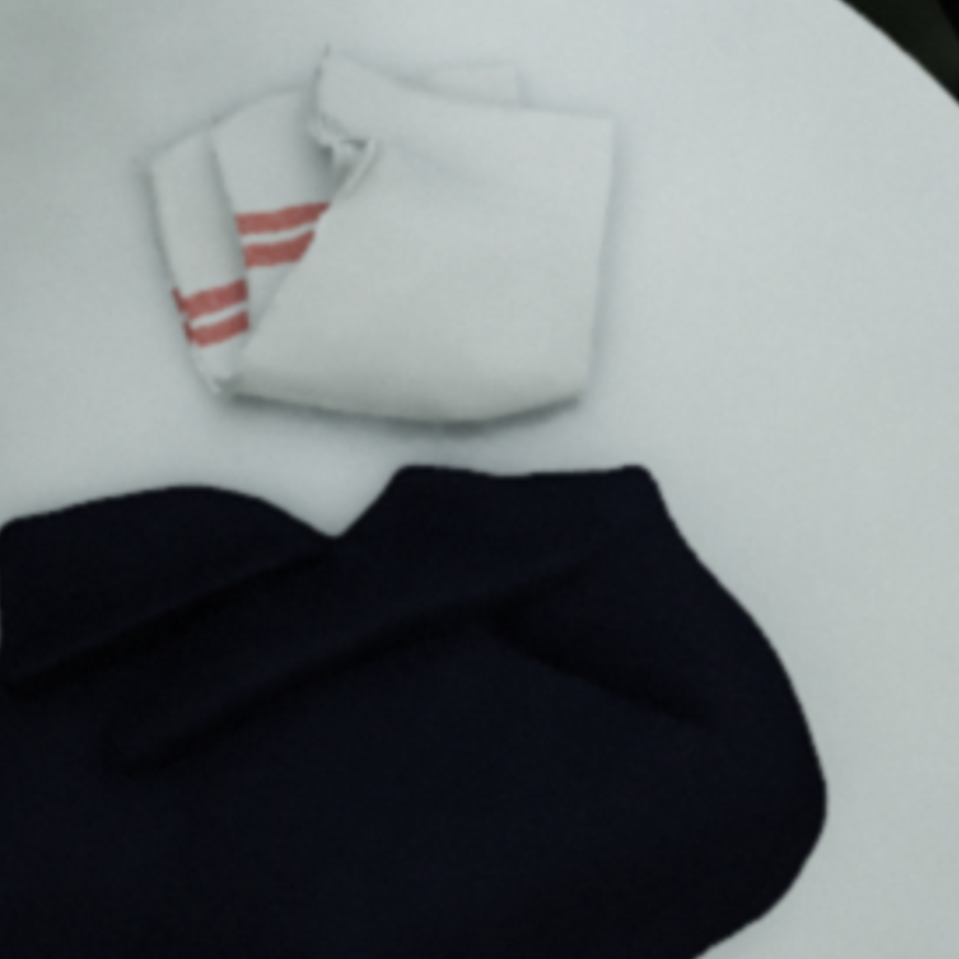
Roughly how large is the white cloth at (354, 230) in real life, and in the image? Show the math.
Real size ≈ 19.9 cm
Opposite edges: (147, 207), (597, 259)
Apparent size = √((597 − 147)² + (259 − 207)²) = 453 px
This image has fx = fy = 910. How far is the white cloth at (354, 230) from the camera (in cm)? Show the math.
Depth = focal length × real size / apparent size = 910 × 19.9 / 453 = 40.0 cm
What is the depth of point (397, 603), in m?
0.346
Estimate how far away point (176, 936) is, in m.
0.314
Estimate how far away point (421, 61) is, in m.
0.451
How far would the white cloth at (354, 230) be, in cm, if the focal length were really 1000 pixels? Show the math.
Depth = focal length × real size / apparent size = 1000 × 19.9 / 453 = 43.9 cm
